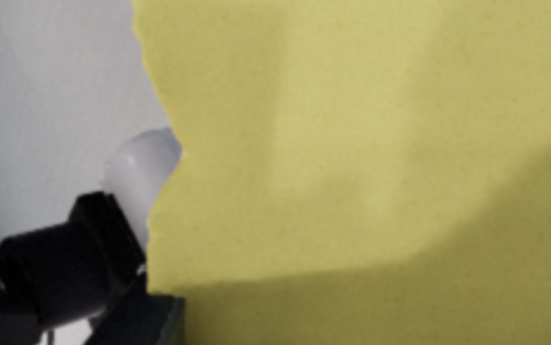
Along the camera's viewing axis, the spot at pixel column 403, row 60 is 8.3 centimetres out.
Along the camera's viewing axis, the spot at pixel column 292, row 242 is 9.2 centimetres out.
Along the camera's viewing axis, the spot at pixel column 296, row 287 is 9.3 centimetres out.
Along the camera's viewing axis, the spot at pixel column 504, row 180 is 8.5 centimetres out.
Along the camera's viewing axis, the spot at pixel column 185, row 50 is 8.8 centimetres out.
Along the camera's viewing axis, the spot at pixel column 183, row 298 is 9.6 centimetres out.
